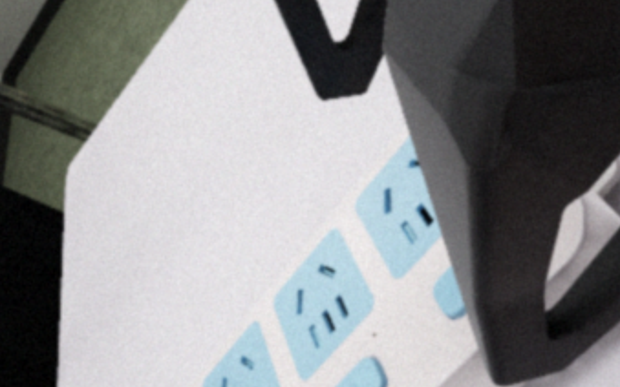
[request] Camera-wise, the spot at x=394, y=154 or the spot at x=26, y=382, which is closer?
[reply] spot at x=394, y=154
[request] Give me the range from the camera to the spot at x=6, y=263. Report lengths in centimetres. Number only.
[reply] 159
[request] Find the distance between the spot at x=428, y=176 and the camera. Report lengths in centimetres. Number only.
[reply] 8
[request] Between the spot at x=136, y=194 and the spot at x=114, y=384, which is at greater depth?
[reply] spot at x=136, y=194
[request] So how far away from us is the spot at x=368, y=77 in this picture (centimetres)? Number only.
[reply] 20
